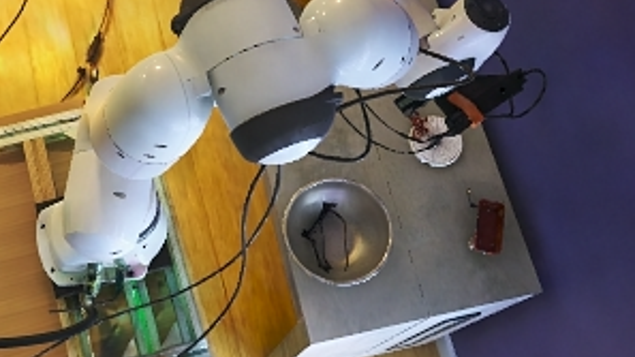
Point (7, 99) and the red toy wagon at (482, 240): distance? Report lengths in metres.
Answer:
Around 1.48 m, point to point.
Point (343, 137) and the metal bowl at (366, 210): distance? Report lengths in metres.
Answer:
Around 0.16 m, point to point.
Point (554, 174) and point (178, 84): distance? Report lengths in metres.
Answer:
Around 0.86 m, point to point.
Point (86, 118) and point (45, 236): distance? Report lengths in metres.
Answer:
Around 0.41 m, point to point.
